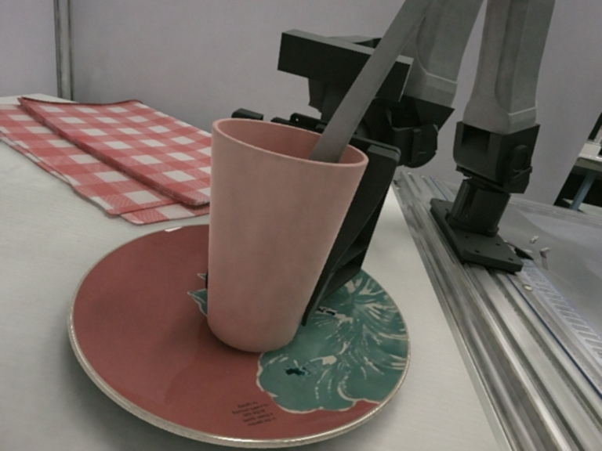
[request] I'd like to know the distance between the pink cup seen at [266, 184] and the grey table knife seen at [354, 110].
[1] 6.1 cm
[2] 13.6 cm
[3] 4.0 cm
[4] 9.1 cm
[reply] 1
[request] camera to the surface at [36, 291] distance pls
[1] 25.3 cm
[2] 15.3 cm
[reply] 1
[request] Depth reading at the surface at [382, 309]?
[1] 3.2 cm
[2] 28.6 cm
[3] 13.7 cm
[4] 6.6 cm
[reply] 2
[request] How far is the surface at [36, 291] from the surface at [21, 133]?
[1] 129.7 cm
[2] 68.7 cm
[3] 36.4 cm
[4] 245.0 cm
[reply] 3
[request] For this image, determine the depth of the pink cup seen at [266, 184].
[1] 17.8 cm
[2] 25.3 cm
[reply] 1
